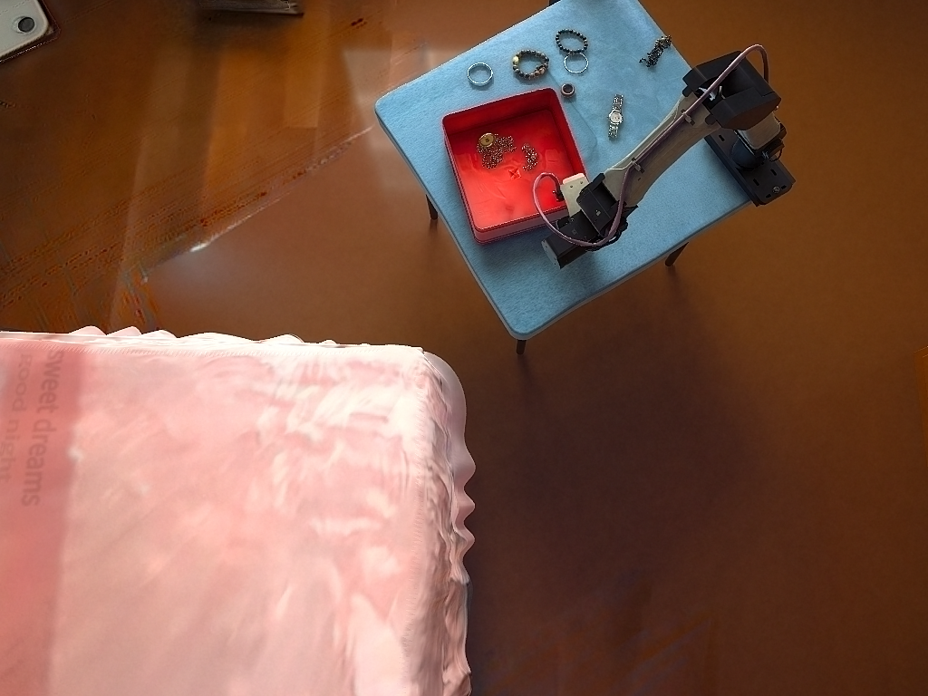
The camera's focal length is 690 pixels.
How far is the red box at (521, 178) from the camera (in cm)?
137.5
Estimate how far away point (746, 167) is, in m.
1.313
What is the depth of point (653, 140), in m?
0.998
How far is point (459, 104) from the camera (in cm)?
143.4
